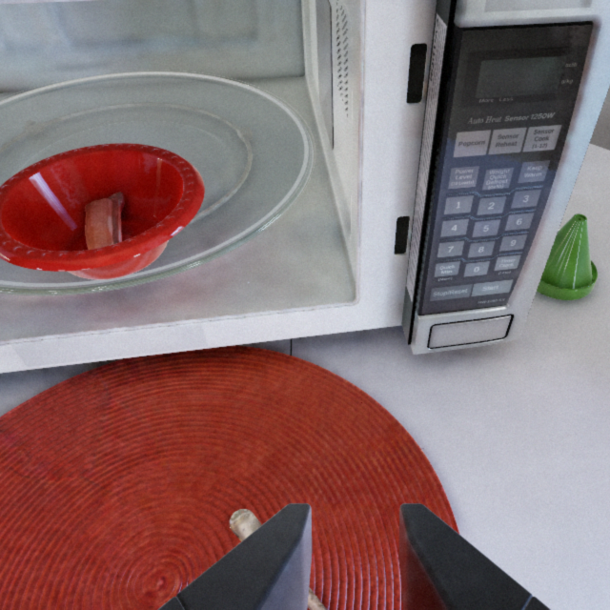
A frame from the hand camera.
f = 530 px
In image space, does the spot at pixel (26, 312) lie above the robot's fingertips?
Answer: yes
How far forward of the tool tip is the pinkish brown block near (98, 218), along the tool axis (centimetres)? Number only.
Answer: 32.2
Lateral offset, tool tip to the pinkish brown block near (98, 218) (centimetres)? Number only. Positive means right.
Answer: -19.7
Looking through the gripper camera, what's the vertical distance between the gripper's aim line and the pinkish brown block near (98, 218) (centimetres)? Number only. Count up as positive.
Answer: 6.0
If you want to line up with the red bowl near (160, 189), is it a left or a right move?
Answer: left
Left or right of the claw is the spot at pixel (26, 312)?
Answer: left
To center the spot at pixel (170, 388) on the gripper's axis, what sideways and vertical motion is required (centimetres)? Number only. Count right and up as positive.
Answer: (-14.5, -7.0)
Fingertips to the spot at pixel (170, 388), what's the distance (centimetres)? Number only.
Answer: 34.8
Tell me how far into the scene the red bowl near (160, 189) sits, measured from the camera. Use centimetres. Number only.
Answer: 42.3
